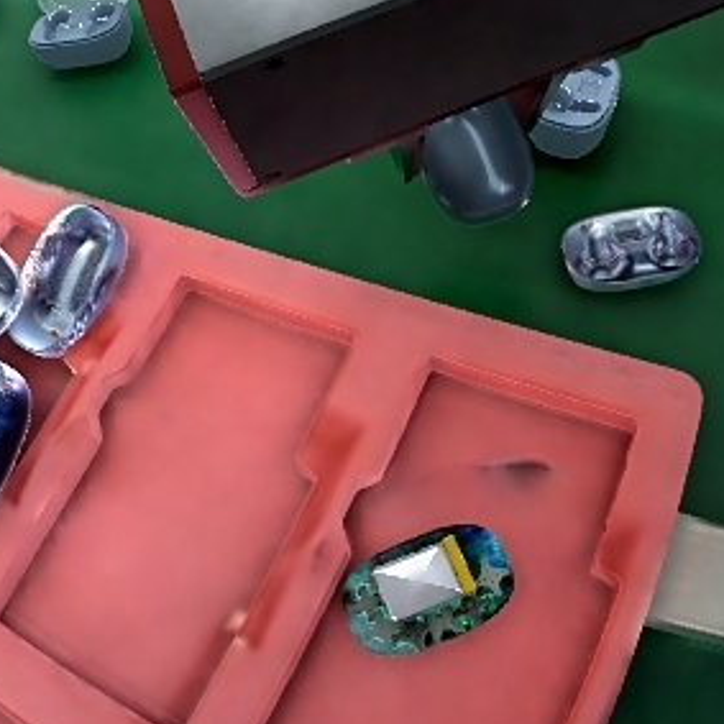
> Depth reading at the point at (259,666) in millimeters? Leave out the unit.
227
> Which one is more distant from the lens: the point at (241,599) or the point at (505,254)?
point at (505,254)
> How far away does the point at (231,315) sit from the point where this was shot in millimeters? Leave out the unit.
294
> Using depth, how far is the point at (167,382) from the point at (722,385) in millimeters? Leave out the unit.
213
